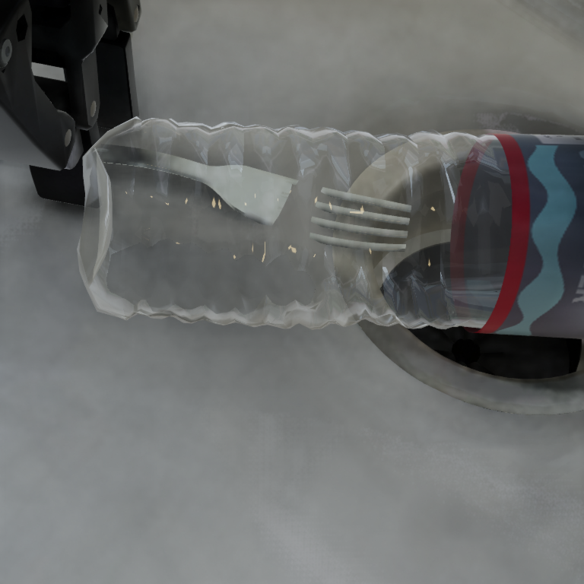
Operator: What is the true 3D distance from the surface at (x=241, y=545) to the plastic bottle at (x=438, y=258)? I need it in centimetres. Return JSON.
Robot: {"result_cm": 8.9}
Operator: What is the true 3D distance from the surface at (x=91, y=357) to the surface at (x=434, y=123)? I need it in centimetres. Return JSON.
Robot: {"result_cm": 15.2}
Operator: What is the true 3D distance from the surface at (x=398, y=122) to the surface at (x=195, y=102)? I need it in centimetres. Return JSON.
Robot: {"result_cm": 7.3}
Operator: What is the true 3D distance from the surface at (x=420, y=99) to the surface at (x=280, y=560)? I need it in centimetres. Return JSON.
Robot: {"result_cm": 17.9}
